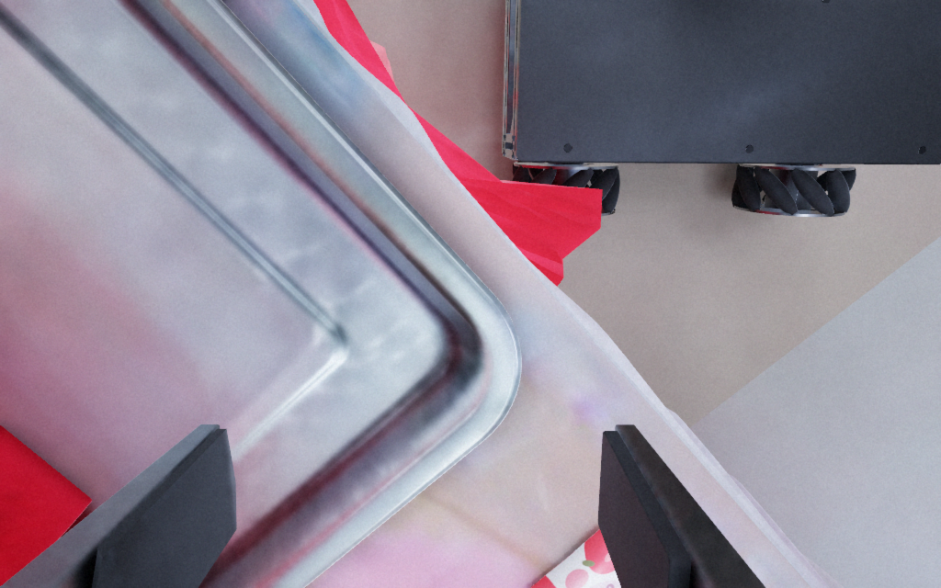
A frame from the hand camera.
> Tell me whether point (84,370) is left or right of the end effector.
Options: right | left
left
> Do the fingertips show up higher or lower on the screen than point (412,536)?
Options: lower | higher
higher
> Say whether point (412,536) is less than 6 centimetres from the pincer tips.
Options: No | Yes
No
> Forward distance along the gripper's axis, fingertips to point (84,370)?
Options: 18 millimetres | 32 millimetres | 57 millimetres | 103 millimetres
57 millimetres
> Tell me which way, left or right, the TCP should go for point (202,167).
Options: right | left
left
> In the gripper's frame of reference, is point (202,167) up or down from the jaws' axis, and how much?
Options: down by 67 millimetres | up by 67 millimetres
up by 67 millimetres
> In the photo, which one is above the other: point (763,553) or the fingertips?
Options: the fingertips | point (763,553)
the fingertips
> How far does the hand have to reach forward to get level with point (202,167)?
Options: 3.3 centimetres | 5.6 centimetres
5.6 centimetres
